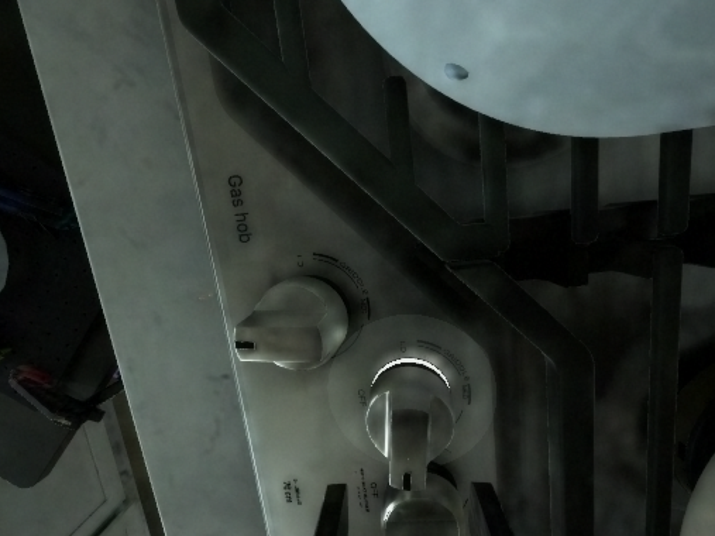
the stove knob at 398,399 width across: 0.04 m.
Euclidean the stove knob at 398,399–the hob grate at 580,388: 0.08 m.
